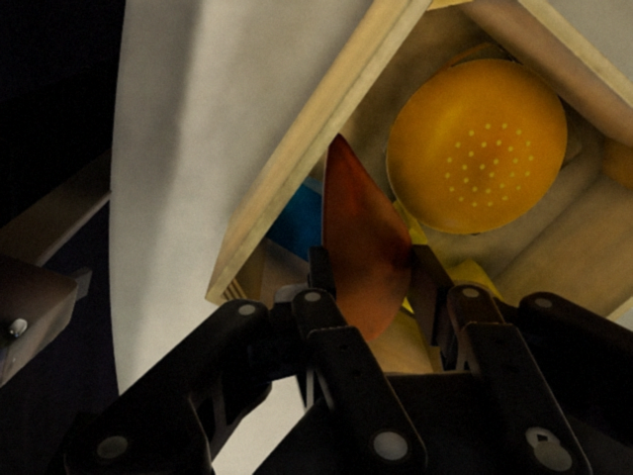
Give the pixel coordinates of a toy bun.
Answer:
(494, 131)

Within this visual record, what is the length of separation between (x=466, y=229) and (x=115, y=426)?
0.487ft

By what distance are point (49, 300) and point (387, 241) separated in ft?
0.361

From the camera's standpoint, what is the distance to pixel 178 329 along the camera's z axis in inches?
9.45

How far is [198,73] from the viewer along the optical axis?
178mm

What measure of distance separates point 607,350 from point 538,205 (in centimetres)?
11.6

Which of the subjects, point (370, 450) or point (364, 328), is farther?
point (364, 328)

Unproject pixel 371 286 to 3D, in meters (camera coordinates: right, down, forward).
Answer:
(0.020, 0.018, 0.163)

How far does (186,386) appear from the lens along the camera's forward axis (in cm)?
9.0

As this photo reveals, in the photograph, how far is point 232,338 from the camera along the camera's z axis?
4.22 inches

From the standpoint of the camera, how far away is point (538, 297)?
4.91 inches

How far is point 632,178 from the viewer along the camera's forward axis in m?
0.180

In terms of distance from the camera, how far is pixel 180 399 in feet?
0.285

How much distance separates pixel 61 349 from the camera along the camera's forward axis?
1212mm

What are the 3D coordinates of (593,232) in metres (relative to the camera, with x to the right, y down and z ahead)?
(0.117, -0.002, 0.188)

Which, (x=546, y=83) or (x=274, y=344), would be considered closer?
(x=274, y=344)

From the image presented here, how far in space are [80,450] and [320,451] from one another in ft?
0.136

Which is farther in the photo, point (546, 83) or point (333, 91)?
point (546, 83)
